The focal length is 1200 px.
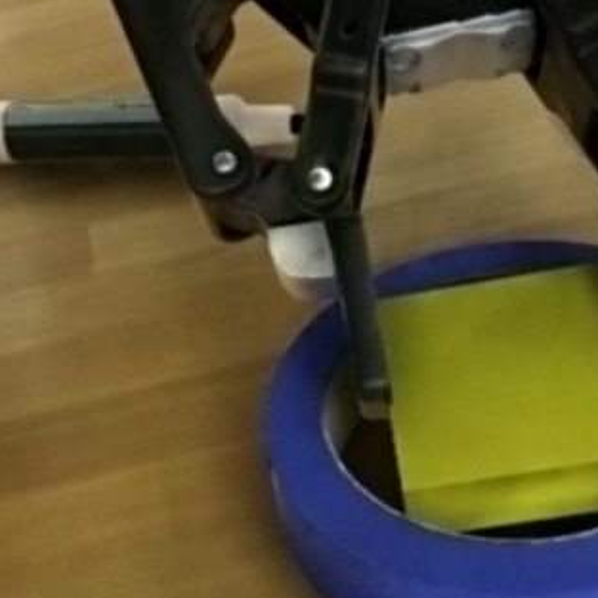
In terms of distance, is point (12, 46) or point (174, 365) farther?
point (12, 46)

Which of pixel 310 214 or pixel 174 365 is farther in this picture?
pixel 174 365

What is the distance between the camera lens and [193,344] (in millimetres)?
300

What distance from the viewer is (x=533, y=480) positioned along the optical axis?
218 millimetres

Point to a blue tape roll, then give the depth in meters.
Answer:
[507, 597], 0.199 meters

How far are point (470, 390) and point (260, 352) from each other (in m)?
0.08

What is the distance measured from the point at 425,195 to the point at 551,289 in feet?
0.32

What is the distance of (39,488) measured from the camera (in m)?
0.27

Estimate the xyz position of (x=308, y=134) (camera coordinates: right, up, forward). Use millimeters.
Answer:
(2, 32, 240)

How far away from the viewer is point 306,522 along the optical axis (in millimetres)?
219

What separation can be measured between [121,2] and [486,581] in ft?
0.45

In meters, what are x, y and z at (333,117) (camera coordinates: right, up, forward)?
(0.007, 0.035, 0.241)

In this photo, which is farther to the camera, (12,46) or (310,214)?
(12,46)

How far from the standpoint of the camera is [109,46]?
0.44 metres

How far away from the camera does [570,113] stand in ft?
0.84

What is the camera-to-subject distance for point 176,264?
0.33 meters

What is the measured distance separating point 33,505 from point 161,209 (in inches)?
4.59

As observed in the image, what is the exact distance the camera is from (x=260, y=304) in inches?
12.18
